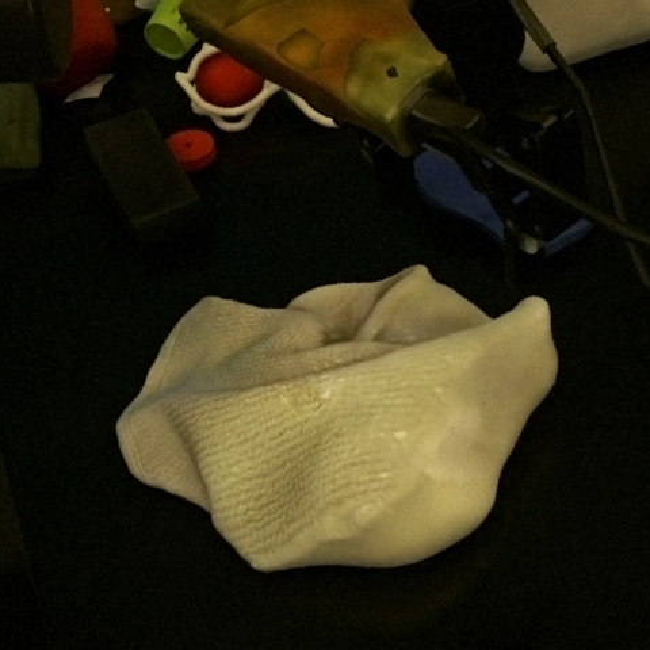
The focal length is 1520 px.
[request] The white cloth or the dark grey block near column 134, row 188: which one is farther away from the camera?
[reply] The dark grey block.
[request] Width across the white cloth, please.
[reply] 24.0 centimeters.
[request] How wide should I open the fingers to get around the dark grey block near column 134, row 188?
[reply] 5.0 centimeters.
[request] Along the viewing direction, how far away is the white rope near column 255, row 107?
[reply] 107.6 centimeters.
